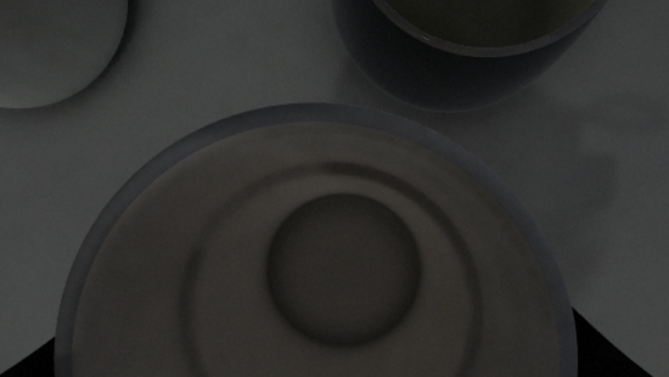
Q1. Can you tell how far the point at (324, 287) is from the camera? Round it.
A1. 15 cm

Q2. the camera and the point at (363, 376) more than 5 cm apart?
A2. Yes

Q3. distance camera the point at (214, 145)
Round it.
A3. 7 cm

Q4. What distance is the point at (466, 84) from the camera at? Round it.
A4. 15 cm

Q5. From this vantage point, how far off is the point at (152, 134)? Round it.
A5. 23 cm

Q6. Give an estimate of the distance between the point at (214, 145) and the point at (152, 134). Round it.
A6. 17 cm

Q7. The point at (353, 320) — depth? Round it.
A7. 15 cm

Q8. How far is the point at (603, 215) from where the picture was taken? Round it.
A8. 21 cm

